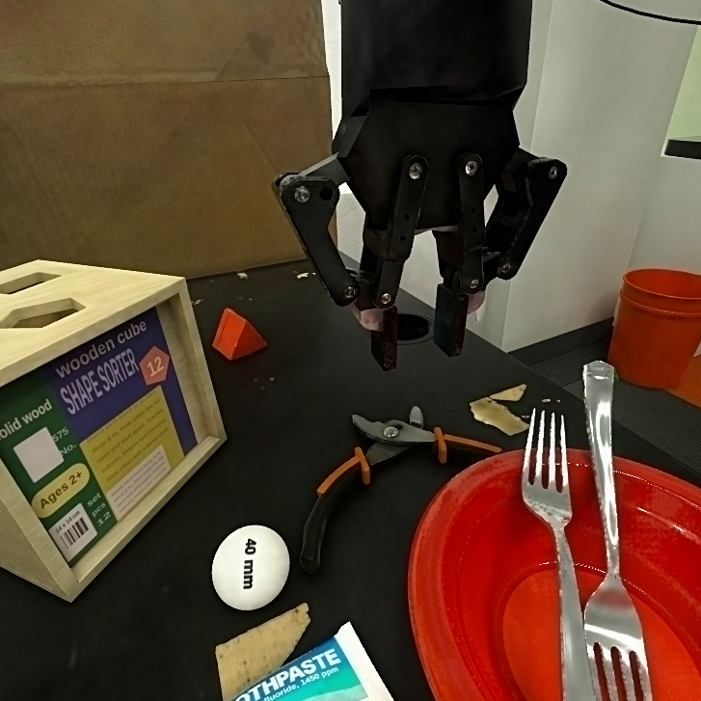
Prompt: Give me the depth of the fork at column 610, row 626. (in cm)
Response: approx. 19.4cm

Prompt: Give me the depth of pixel column 596, row 148. (in cm)
Response: approx. 137.5cm

Prompt: Give me the depth of the white ball at column 240, row 565. (in cm)
Response: approx. 20.4cm

Prompt: Give me the depth of the pliers at column 385, row 434. (in cm)
Response: approx. 31.5cm

Prompt: Give me the depth of the orange bucket at column 653, row 320. (in cm)
Response: approx. 145.7cm

Prompt: Give me the depth of pixel column 621, row 213. (in cm)
Response: approx. 157.6cm

